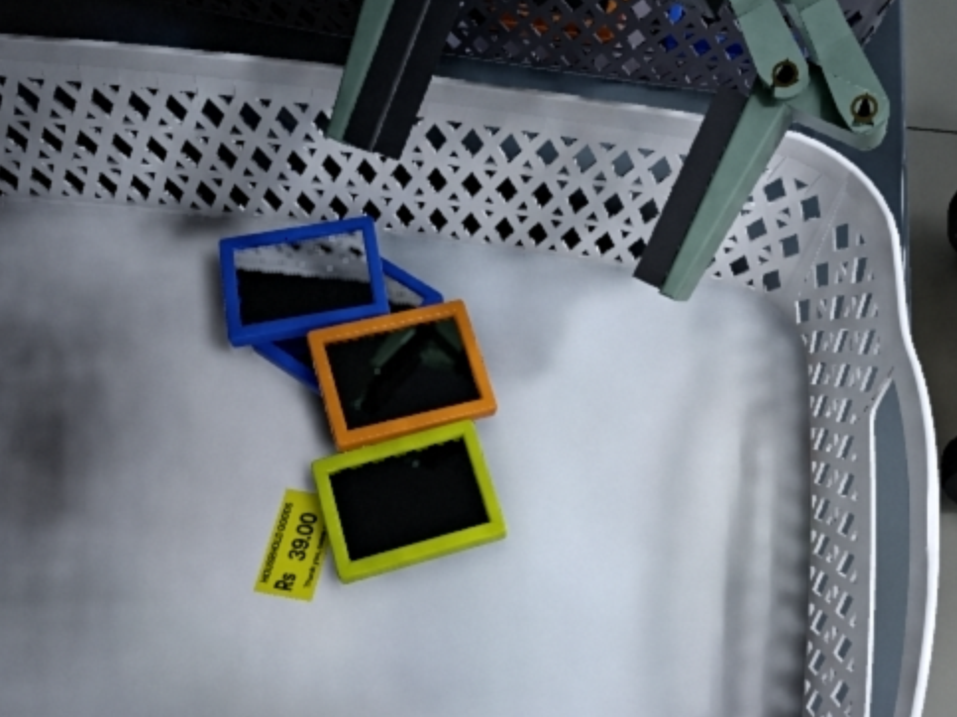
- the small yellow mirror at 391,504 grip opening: 52 millimetres
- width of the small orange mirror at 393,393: 53 millimetres
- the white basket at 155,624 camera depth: 336 millimetres
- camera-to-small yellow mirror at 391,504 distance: 350 millimetres
